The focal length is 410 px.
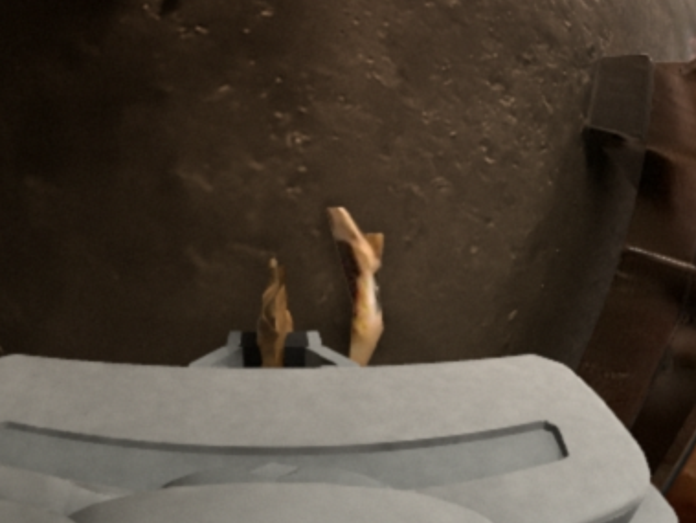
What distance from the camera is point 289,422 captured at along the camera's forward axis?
9.1cm

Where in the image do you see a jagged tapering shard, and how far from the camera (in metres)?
(280, 323), 0.147 metres

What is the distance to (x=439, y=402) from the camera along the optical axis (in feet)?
0.338

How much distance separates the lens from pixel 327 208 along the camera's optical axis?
218 mm

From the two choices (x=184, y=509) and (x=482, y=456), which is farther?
(x=482, y=456)

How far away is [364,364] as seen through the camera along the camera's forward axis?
0.827 ft

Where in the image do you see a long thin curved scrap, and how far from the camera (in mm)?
[346,232], 223 mm

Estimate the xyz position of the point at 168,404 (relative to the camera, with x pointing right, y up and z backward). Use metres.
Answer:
(-0.045, -0.037, -0.091)

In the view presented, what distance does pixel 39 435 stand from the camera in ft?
0.234

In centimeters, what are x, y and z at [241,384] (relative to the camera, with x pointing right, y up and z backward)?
(-2.8, -3.4, -10.5)

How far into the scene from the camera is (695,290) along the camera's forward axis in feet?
0.757

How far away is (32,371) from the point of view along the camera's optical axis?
0.300 feet

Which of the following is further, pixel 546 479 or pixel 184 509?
pixel 546 479

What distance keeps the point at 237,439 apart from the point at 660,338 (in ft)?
0.992

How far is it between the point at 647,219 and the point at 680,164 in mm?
55

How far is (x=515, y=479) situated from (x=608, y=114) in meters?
0.351

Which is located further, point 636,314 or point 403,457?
point 636,314

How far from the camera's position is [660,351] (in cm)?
23.6

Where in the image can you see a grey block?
(630,114)

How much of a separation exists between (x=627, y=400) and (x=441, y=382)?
9.42 inches
